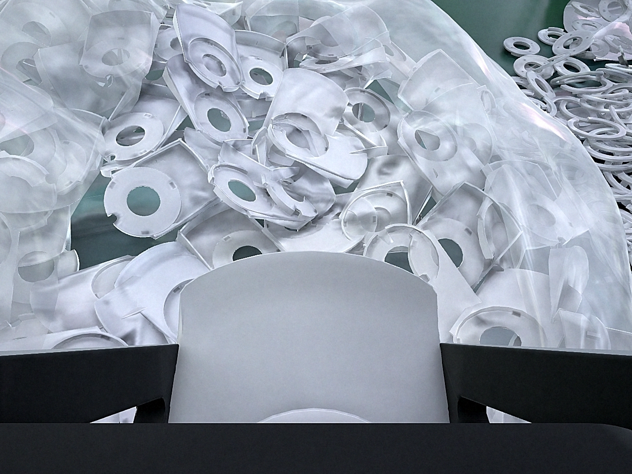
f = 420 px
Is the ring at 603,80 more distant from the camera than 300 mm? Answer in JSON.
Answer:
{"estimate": true}
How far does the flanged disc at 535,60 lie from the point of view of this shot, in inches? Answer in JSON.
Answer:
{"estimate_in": 20.3}
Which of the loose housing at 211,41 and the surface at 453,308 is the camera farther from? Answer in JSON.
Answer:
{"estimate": "loose housing at 211,41"}
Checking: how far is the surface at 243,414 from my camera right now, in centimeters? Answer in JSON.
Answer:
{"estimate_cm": 8.5}
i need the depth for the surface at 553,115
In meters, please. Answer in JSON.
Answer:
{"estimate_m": 0.448}
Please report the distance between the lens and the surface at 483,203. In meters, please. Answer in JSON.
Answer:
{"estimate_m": 0.300}
